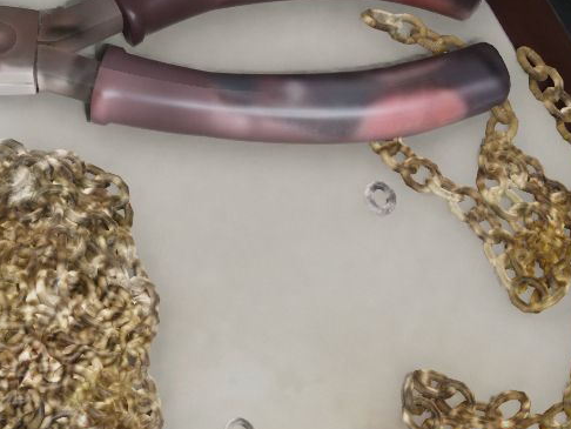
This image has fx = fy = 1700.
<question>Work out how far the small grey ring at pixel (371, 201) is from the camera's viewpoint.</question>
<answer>35.7 cm</answer>
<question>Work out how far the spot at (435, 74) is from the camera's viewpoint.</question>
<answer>36.0 cm</answer>
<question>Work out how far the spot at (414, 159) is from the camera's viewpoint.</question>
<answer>36.0 cm</answer>
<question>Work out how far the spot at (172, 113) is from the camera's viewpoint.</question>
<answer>35.5 cm</answer>
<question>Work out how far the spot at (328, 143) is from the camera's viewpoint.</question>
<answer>36.2 cm</answer>
